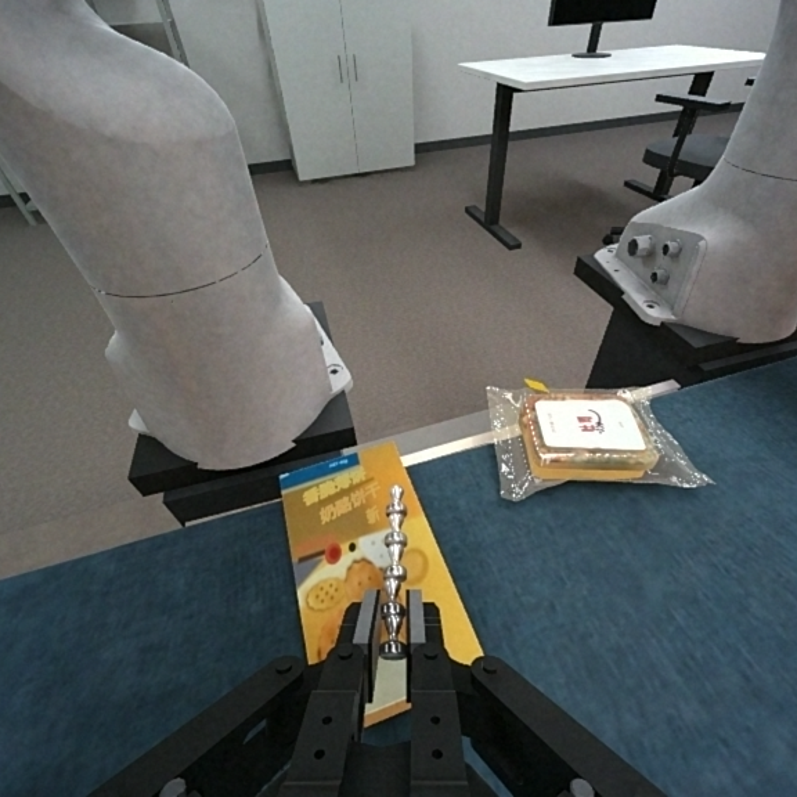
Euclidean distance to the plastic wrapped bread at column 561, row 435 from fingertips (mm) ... 194
